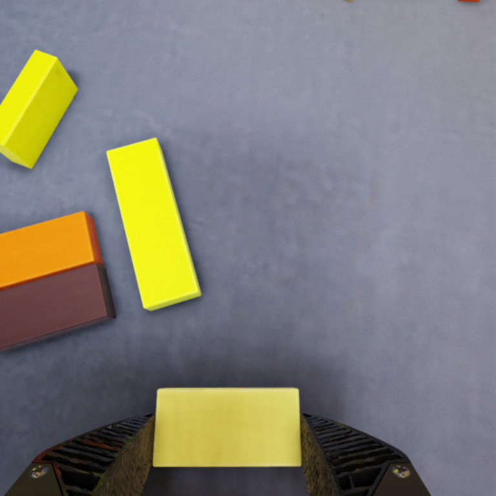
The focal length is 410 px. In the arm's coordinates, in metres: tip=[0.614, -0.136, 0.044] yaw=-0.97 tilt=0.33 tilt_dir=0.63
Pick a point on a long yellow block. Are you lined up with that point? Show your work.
Long yellow block: pixel (165, 285)
Spot straight below the gripper: (232, 409)
Offset right in the image ≈ -0.034 m
Offset up in the image ≈ 0.061 m
Image right, in the arm's axes = (cos(yaw), sin(yaw)) = (cos(-0.97), sin(-0.97)) = (0.565, -0.825)
Image up, in the arm's axes = (-sin(yaw), cos(yaw)) = (0.825, 0.565)
Move = offset right * image right + offset up * image up = -0.034 * (0.565, -0.825) + 0.061 * (0.825, 0.565) = (0.031, 0.063) m
Goal = tip + move = (0.614, -0.136) + (0.031, 0.063) = (0.645, -0.073) m
Distance to move = sqrt(0.031^2 + 0.063^2) = 0.070 m
Lined up (within 0.02 m)? 0.070 >= 0.02, so no
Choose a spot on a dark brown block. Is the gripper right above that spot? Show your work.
Dark brown block: pixel (35, 310)
Spot straight below the gripper: (232, 409)
Offset right in the image ≈ -0.097 m
Offset up in the image ≈ 0.047 m
Image right, in the arm's axes = (cos(yaw), sin(yaw)) = (cos(-0.97), sin(-0.97)) = (0.565, -0.825)
Image up, in the arm's axes = (-sin(yaw), cos(yaw)) = (0.825, 0.565)
Move = offset right * image right + offset up * image up = -0.097 * (0.565, -0.825) + 0.047 * (0.825, 0.565) = (-0.016, 0.107) m
Goal = tip + move = (0.614, -0.136) + (-0.016, 0.107) = (0.598, -0.029) m
Distance to move = sqrt((-0.016)^2 + 0.107^2) = 0.108 m
Lined up (within 0.02 m)? 0.108 >= 0.02, so no
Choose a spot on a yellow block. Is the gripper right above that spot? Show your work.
Yellow block: pixel (29, 116)
Spot straight below the gripper: (232, 409)
Offset right in the image ≈ -0.109 m
Offset up in the image ≈ 0.150 m
Image right, in the arm's axes = (cos(yaw), sin(yaw)) = (cos(-0.97), sin(-0.97)) = (0.565, -0.825)
Image up, in the arm's axes = (-sin(yaw), cos(yaw)) = (0.825, 0.565)
Move = offset right * image right + offset up * image up = -0.109 * (0.565, -0.825) + 0.150 * (0.825, 0.565) = (0.062, 0.175) m
Goal = tip + move = (0.614, -0.136) + (0.062, 0.175) = (0.676, 0.039) m
Distance to move = sqrt(0.062^2 + 0.175^2) = 0.186 m
Lined up (within 0.02 m)? 0.186 >= 0.02, so no
